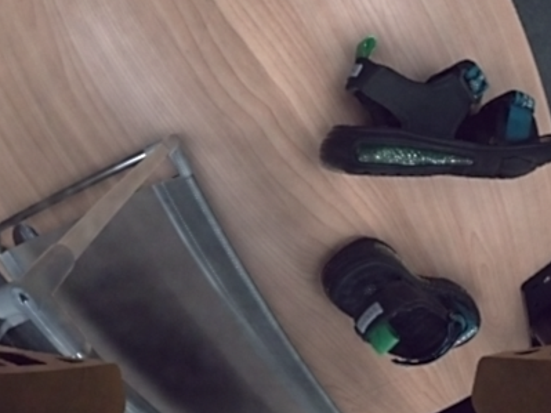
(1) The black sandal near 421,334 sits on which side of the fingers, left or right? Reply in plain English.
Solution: To grasp the black sandal near 421,334, the jaws have to slide right.
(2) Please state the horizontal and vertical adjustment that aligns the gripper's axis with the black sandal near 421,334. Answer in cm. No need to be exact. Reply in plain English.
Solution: Aligning the claw with the black sandal near 421,334 in gripper coordinates takes 13 centimetres right and 11 centimetres down.
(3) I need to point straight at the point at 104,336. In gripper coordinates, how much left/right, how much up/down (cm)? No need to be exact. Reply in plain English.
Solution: To line the gripper up with the point at 104,336 in its own frame, it should move 21 centimetres left and 12 centimetres down.
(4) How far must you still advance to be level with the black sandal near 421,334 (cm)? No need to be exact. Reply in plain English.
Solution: The black sandal near 421,334 lies ahead of the gripper tips, along the gripper axis, by 25 centimetres.
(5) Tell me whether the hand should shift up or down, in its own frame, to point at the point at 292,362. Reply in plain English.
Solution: In the tool frame, pointing straight at the point at 292,362 requires the gripper to move down.
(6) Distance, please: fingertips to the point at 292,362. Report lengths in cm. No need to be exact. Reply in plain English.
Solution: The distance from the fingertips to the point at 292,362 is 32 centimetres.
